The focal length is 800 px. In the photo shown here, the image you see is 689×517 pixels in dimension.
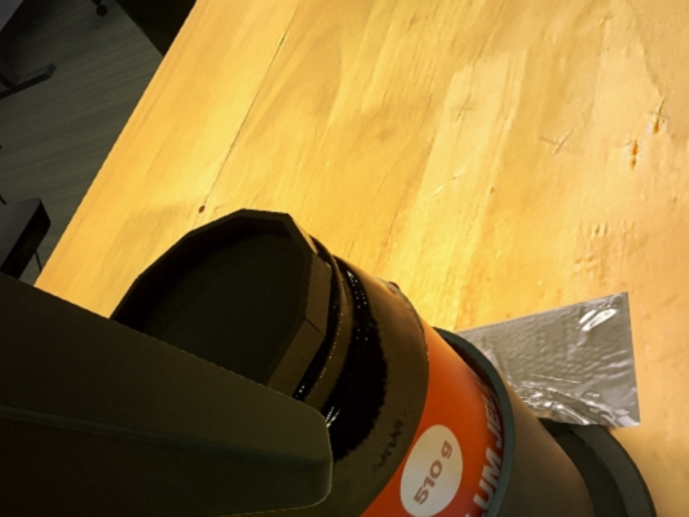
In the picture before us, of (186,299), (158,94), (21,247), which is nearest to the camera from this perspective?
(186,299)

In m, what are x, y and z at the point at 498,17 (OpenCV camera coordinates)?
(0.078, -0.122, 0.407)

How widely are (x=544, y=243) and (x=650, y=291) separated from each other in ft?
0.158

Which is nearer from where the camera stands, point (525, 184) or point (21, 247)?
point (525, 184)

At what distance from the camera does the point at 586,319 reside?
270mm

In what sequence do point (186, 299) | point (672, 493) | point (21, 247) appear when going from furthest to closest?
point (21, 247), point (672, 493), point (186, 299)

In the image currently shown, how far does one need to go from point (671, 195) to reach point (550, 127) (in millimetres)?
71

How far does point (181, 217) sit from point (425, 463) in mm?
335

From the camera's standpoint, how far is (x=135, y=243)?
483 mm

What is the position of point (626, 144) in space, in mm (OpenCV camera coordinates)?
(108, -44, 307)

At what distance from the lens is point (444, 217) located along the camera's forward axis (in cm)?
34.1

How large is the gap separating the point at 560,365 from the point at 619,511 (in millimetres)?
56

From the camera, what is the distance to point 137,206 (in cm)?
51.0

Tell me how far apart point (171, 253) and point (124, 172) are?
0.392m

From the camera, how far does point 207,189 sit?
472 mm

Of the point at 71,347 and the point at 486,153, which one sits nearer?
the point at 71,347

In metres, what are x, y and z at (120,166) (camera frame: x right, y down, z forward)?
(-0.157, -0.065, 0.562)

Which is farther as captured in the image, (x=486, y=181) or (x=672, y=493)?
(x=486, y=181)

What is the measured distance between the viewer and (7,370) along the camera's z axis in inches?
2.43

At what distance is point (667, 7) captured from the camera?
0.340 metres

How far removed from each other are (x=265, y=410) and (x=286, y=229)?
9.8 centimetres

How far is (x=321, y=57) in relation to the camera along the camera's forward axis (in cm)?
48.9

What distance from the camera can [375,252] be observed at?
1.156ft
